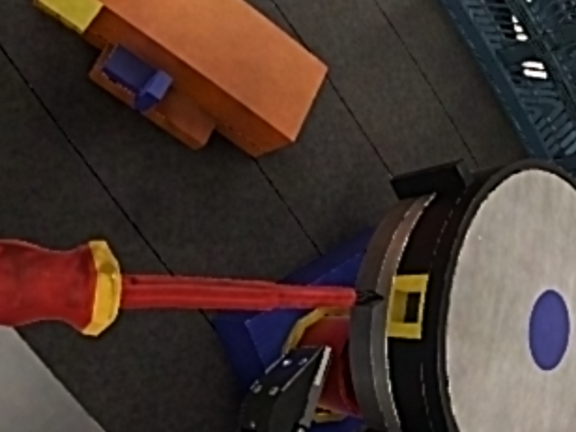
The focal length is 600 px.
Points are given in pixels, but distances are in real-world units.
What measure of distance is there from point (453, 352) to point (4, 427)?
86.4 centimetres

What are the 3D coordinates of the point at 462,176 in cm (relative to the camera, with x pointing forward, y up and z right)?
(23.9, 1.6, 7.2)

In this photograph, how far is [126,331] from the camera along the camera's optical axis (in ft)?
0.987

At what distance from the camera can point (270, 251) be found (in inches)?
13.94

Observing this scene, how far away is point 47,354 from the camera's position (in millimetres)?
277

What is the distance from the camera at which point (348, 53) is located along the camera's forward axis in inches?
16.04

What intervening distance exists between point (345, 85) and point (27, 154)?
0.216 m

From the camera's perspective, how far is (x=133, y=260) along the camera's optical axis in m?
0.308

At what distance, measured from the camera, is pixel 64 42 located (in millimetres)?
299

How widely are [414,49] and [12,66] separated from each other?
29.6 centimetres

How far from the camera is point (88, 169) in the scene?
300 millimetres

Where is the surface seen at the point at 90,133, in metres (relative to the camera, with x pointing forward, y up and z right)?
(0.302, 0.044, -0.104)

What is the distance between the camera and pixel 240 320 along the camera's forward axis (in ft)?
0.987

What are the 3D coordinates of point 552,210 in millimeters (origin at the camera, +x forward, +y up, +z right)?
(258, 2, 122)

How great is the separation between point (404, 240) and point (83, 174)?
0.166 metres

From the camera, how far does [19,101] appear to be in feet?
0.926
